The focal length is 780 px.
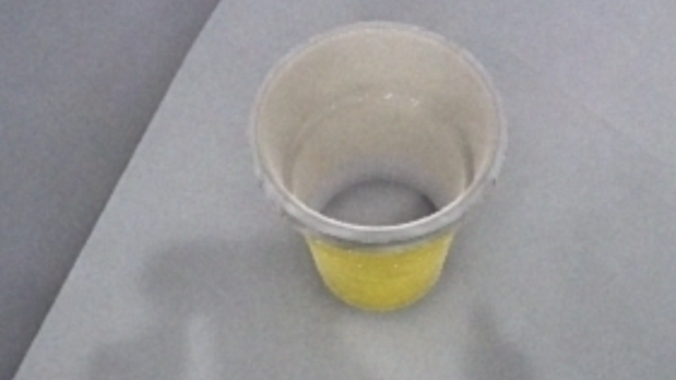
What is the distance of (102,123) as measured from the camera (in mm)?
301

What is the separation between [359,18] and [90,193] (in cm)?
13.8

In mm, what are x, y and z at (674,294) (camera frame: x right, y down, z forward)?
(125, 39, 278)

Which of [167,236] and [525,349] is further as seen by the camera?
[167,236]

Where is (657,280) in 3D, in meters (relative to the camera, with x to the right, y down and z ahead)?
(0.120, 0.034, 0.281)

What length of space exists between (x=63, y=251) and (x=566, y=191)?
0.644ft

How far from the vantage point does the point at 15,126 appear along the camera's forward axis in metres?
0.255

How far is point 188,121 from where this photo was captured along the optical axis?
329 mm

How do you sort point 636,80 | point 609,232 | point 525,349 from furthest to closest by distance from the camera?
1. point 636,80
2. point 609,232
3. point 525,349

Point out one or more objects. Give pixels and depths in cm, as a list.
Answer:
- cup [419,114]: 25.6 cm

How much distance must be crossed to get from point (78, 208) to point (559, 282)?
0.606 feet

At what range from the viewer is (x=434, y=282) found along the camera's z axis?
28.3 cm

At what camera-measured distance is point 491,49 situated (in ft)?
1.109

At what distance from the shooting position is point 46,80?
26.3cm

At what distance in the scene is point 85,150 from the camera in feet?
0.971

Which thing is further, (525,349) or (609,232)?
(609,232)

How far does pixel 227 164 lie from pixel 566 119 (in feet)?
0.460

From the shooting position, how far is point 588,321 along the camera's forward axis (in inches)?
10.83
